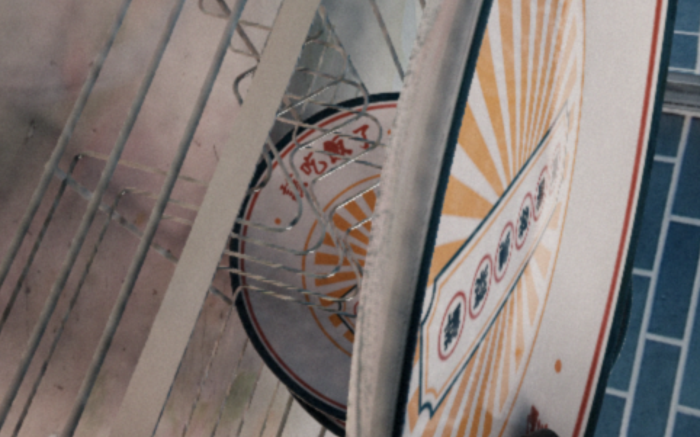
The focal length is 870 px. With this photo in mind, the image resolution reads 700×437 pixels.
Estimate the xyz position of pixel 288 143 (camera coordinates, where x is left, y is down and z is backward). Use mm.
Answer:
(33, -41, -465)

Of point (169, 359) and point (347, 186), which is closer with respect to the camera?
point (169, 359)

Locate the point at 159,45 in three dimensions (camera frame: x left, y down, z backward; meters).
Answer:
(0.065, -0.059, -0.295)

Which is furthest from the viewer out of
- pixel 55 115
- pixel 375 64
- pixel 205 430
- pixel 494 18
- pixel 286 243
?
pixel 375 64

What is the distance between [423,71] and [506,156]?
0.070 metres

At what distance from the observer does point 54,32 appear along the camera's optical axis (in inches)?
12.73

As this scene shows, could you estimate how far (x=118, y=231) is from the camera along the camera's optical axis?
1.256 feet

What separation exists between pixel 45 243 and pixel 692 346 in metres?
0.705

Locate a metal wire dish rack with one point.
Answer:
(166, 354)

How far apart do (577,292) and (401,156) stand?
0.512 feet

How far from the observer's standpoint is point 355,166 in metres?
0.475

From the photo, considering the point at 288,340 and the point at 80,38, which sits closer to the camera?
the point at 80,38

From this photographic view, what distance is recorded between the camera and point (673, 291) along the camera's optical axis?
0.881 metres

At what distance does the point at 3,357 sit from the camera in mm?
331

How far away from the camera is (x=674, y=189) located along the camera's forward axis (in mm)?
905

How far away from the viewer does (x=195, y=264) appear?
242mm

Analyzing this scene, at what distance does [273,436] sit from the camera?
586 millimetres

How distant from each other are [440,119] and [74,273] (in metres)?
0.315
